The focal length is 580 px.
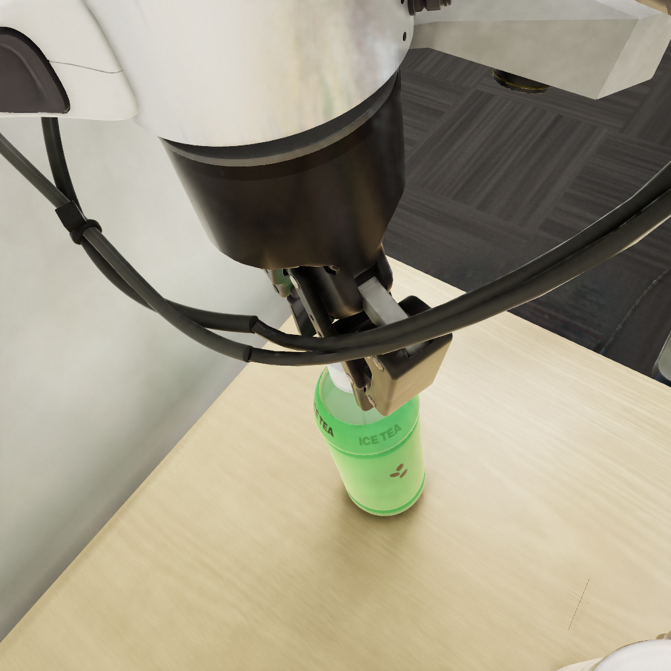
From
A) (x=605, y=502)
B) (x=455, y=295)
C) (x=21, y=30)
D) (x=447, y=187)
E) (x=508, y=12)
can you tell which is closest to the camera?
(x=21, y=30)

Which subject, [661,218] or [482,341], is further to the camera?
[482,341]

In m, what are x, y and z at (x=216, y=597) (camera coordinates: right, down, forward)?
(-0.093, 0.204, 0.448)

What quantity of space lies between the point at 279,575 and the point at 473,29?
405mm

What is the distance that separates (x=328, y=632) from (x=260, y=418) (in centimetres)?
18.7

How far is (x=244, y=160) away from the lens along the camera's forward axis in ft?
0.496

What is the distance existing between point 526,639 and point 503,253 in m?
1.302

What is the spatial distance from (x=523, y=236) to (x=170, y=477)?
134.3 centimetres

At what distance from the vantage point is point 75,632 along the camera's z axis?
45.1 cm

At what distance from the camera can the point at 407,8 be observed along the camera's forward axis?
0.146 metres

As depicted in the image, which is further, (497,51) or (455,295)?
(455,295)

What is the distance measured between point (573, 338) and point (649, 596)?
108.6 centimetres

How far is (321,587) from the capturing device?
0.440 m

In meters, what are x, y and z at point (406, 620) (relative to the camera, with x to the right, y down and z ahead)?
(0.052, 0.208, 0.419)

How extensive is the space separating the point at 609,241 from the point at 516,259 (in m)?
1.523

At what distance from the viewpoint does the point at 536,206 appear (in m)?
1.653

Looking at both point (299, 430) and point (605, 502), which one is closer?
point (605, 502)

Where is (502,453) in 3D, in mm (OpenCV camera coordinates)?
(138, 97, 473)

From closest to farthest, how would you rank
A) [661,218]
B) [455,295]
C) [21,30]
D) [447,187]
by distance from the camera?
[661,218] < [21,30] < [455,295] < [447,187]

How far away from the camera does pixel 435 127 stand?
1.899 m

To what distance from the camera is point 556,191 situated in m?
1.670

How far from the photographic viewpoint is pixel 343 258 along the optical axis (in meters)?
0.191

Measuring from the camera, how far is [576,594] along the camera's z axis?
16.16 inches
